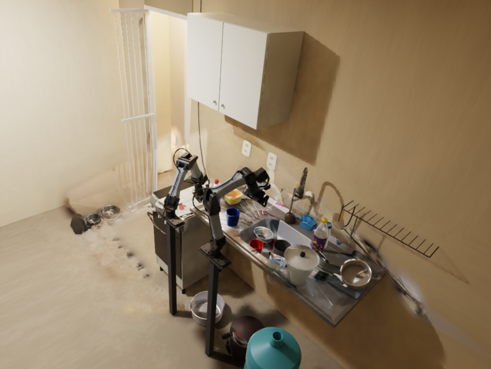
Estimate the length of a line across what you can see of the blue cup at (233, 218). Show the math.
Real size ≈ 12.6 cm
Edge pixels: (233, 207), (233, 226)
Size in the image = 226 - 207 = 19 px
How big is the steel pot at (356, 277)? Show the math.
Real size ≈ 17.3 cm
Edge pixels: (340, 268), (370, 278)
Size in the image = sqrt((370 - 340)^2 + (278 - 268)^2) = 32 px
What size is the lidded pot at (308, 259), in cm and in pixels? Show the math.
Real size ≈ 18.6 cm
Edge pixels: (285, 257), (319, 257)
Size in the image = 319 - 285 = 34 px
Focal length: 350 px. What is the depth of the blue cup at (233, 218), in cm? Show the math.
Distance = focal length * real size / size in the image = 350 * 12.6 / 19 = 232.1 cm
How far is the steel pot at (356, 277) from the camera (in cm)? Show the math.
Distance = focal length * real size / size in the image = 350 * 17.3 / 32 = 189.2 cm
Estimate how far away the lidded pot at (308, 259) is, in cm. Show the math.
Distance = focal length * real size / size in the image = 350 * 18.6 / 34 = 191.5 cm
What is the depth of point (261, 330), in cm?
183.1
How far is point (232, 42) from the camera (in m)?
1.98
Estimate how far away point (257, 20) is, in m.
2.19
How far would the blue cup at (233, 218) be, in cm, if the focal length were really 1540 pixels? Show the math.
Distance = focal length * real size / size in the image = 1540 * 12.6 / 19 = 1021.3 cm
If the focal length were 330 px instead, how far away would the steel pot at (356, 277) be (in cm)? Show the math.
Distance = focal length * real size / size in the image = 330 * 17.3 / 32 = 178.4 cm
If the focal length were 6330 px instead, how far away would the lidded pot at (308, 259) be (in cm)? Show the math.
Distance = focal length * real size / size in the image = 6330 * 18.6 / 34 = 3462.9 cm
